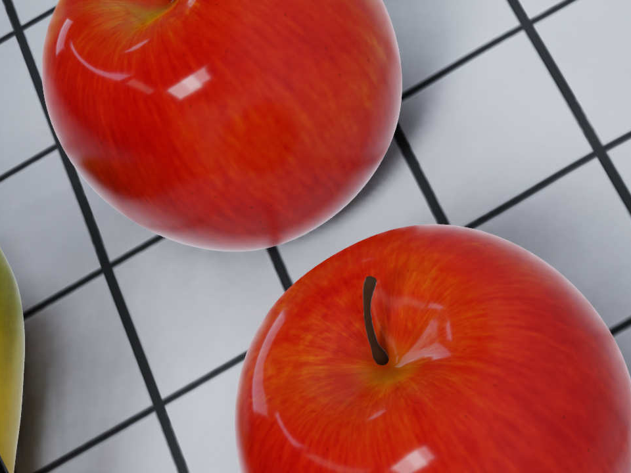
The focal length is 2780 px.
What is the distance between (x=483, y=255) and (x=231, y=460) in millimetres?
114

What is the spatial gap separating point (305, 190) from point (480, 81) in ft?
0.221

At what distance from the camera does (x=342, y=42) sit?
62.0 cm

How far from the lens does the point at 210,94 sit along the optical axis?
610 mm

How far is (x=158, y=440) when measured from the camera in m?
0.650

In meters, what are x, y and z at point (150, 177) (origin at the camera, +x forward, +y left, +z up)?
(0.622, 0.037, 0.013)

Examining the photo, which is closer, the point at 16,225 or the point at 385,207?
the point at 385,207

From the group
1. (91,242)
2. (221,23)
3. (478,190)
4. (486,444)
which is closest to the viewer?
(486,444)

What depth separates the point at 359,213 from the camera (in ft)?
2.180

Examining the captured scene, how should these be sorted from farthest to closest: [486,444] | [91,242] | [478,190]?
[91,242], [478,190], [486,444]

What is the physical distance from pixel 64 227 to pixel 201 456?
3.53 inches

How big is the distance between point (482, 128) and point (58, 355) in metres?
0.117

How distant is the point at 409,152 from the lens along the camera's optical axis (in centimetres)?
66.9

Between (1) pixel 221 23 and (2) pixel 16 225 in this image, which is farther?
(2) pixel 16 225

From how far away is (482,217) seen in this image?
0.648 m

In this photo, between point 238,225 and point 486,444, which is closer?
point 486,444

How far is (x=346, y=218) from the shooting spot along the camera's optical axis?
26.20 inches

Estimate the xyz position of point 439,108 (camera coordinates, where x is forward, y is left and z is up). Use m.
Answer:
(0.674, -0.030, 0.031)

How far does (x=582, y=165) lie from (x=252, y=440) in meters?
0.134

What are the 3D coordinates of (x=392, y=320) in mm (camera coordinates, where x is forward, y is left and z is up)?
(549, -15, -17)

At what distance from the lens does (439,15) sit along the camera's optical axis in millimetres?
691

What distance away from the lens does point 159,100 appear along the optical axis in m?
0.612

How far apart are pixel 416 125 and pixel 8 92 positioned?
12.7 cm
